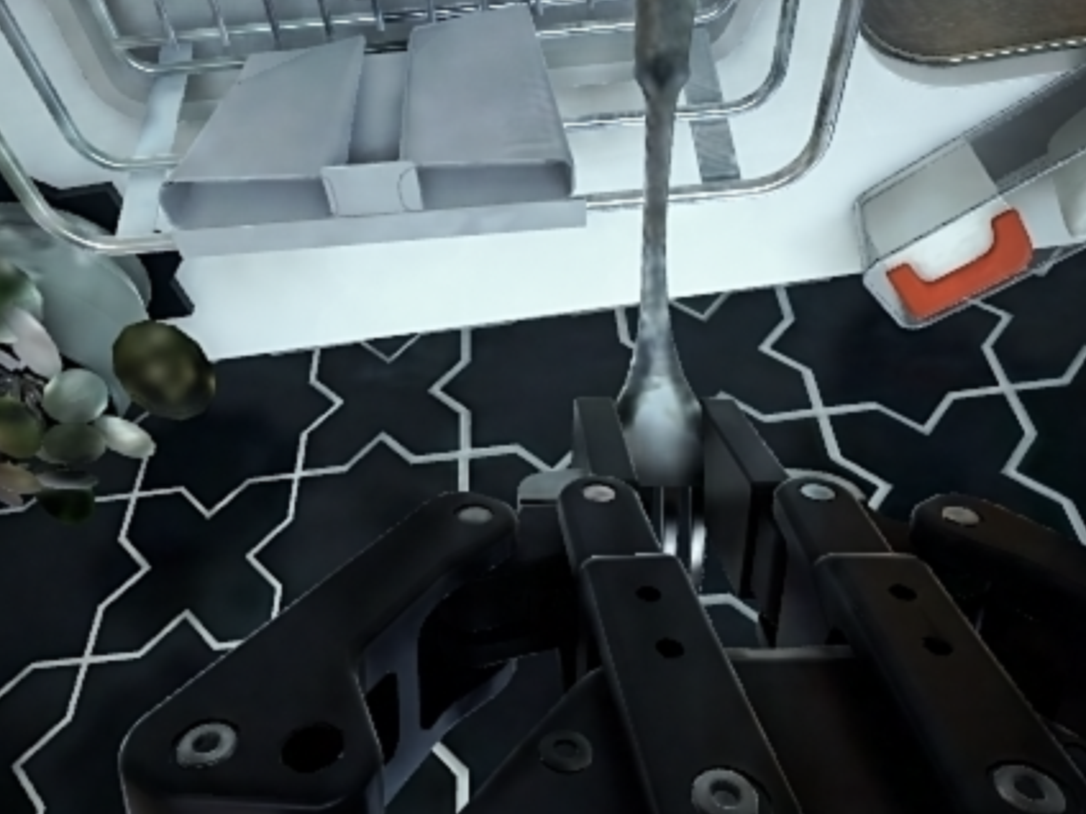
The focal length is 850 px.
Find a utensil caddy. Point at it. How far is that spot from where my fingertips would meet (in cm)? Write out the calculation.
Where the fingertips would meet: at (650, 443), depth ≈ 17.0 cm
Utensil caddy: at (354, 154), depth ≈ 35.5 cm
Forward = object depth − fingertip depth = 35.5 − 17.0 = 18.5 cm
Right of the fingertips ≈ -9.5 cm
Down from the fingertips ≈ -10.1 cm
Distance = √(forward² + right² + down²) = √(18.5² + (-9.5)² + (-10.1)²) = 23.1 cm
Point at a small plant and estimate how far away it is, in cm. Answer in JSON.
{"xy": [57, 364], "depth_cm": 41.3}
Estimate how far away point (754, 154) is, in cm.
48.5
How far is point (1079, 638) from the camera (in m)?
0.105
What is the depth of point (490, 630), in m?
0.121
